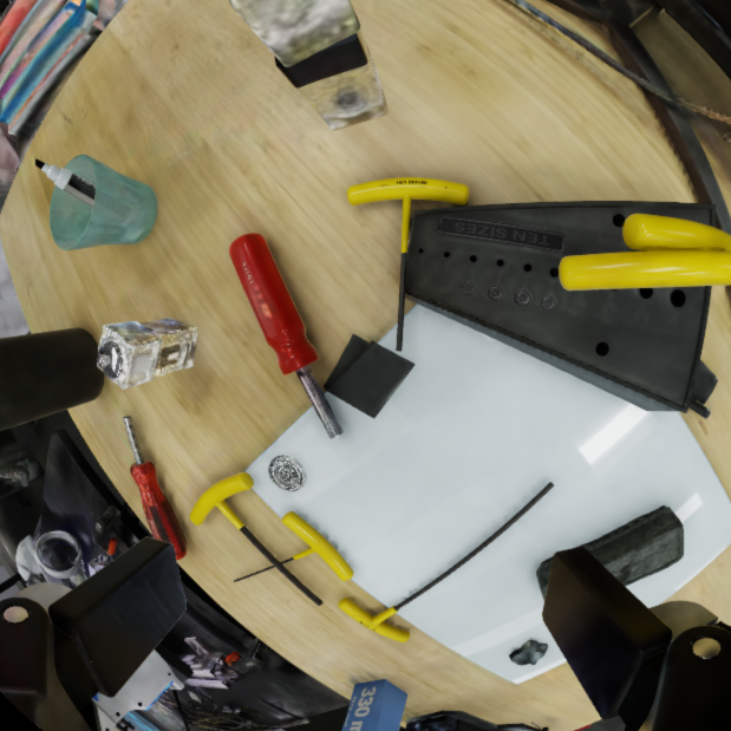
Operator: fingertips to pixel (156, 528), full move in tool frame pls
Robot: 22.1cm to the left; 12.6cm down; 21.5cm forward
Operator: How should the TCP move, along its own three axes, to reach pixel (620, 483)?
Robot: 18.7cm to the right; 5.0cm down; 15.4cm forward
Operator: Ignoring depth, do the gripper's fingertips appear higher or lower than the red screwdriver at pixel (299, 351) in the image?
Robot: Lower
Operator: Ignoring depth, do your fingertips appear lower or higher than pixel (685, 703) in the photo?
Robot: Higher
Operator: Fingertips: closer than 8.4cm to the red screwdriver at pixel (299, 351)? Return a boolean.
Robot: False
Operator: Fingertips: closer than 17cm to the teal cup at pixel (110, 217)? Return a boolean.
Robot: False
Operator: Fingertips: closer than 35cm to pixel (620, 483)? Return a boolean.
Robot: True
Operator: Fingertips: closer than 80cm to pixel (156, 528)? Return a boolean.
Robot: True
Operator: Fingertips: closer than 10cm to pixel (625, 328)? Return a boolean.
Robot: False
